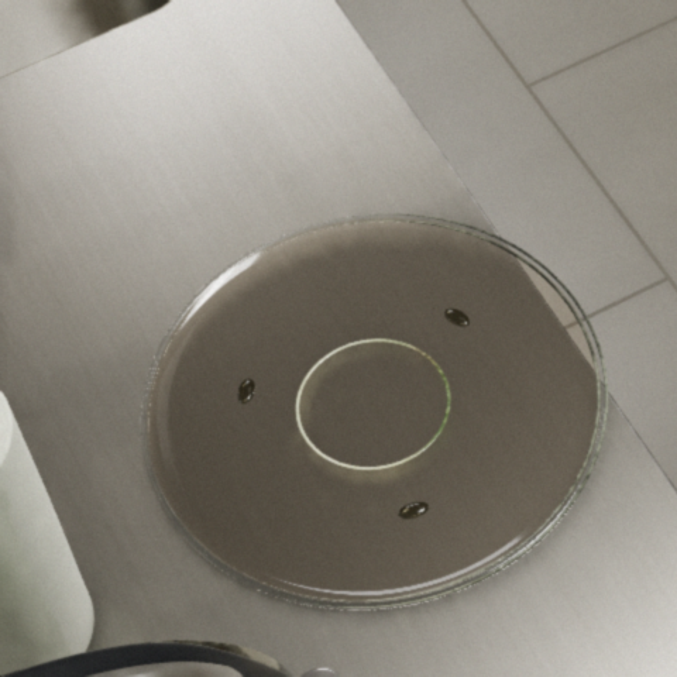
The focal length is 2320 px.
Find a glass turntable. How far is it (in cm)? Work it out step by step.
Pixel: (412, 394)
Edges: (141, 411), (607, 411)
Apparent size = 607 - 141 = 466 px
True size ≈ 26.4 cm
Depth = focal length · true size / apparent size = 2320 · 26.4 / 466 = 131.4 cm
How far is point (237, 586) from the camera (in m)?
1.253
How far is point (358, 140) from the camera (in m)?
1.423
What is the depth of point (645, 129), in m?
2.527
